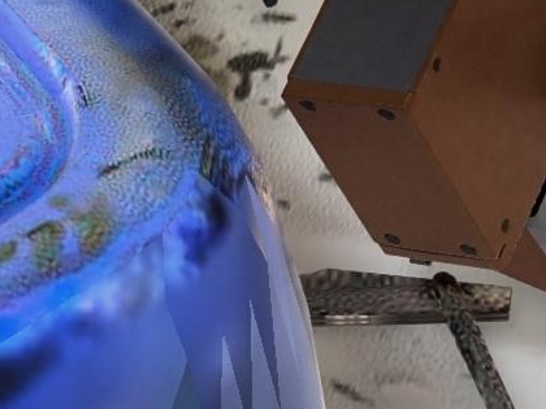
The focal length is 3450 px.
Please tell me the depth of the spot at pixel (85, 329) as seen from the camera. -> about 29.1 inches
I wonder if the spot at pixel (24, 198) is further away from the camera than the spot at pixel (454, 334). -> no
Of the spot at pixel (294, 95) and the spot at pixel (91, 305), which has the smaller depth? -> the spot at pixel (91, 305)
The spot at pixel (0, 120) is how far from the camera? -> about 30.2 inches
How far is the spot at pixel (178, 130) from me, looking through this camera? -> about 29.9 inches
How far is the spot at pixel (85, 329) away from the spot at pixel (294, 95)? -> about 10.5 inches
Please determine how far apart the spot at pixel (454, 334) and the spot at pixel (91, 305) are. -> about 16.6 inches
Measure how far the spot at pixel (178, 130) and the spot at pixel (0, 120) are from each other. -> about 1.6 inches
